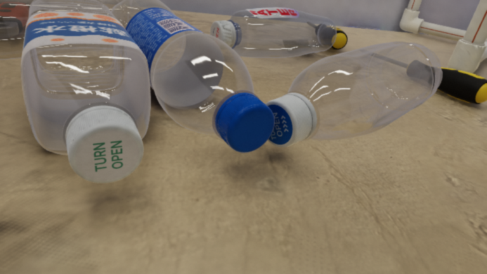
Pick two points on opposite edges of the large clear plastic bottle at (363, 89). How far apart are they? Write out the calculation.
Physical size ≈ 6.2 cm
Opposite edges: (354, 50), (374, 131)
Size in the image = √((374 - 354)² + (131 - 50)²) = 83 px
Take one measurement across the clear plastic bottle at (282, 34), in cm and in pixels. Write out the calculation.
Physical size ≈ 5.9 cm
Opposite edges: (282, 7), (282, 57)
Size in the image = 57 - 7 = 50 px
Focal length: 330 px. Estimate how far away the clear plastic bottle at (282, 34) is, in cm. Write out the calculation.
Distance from the camera = focal length × physical size / size in the image = 330 × 5.9 / 50 = 38.9 cm
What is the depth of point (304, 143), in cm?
23.8
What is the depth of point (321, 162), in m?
0.218
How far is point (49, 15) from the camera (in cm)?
20.2
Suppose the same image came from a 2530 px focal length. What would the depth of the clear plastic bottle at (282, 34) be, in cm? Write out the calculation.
Distance from the camera = focal length × physical size / size in the image = 2530 × 5.9 / 50 = 298.5 cm
